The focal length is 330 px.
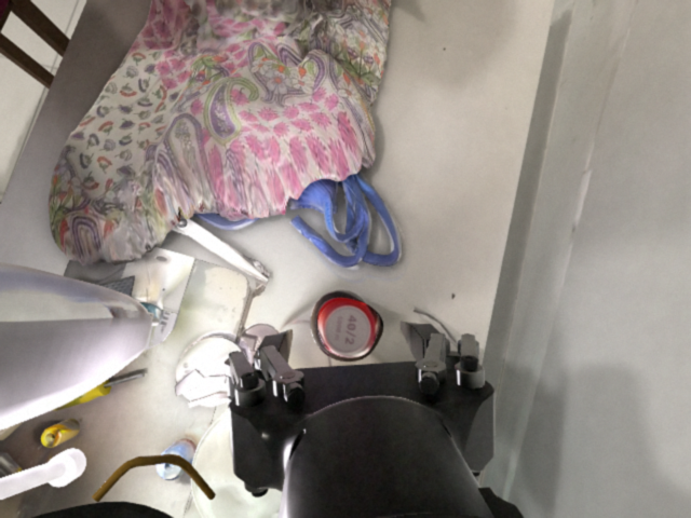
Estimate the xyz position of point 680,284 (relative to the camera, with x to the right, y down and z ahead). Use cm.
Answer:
(23.0, 1.7, 22.8)

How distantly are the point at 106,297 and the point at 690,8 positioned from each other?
50.9 cm

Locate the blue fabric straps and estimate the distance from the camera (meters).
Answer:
[357, 223], 0.323 meters

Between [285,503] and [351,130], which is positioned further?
[351,130]

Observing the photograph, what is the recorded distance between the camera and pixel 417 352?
18.8cm

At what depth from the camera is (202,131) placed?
291 millimetres

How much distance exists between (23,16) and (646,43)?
115.8 centimetres

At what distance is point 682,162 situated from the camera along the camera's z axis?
25.2 centimetres

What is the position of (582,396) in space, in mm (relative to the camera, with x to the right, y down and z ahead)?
(202, 117, 284)

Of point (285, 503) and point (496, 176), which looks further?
point (496, 176)

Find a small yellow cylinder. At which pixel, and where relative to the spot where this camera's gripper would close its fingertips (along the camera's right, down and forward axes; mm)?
(57, 431), offset (-248, 100, 53)

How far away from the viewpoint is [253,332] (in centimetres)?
32.3

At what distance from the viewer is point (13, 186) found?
335 mm

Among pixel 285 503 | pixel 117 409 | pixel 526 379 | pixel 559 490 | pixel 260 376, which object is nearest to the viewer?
pixel 285 503

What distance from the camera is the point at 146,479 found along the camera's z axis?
30.2 cm

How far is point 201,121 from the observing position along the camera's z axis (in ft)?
0.965

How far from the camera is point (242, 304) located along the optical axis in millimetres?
326

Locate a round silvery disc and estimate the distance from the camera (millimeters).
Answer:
(215, 355), 312 millimeters

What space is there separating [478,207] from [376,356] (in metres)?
0.186

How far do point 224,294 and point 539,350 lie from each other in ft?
1.099
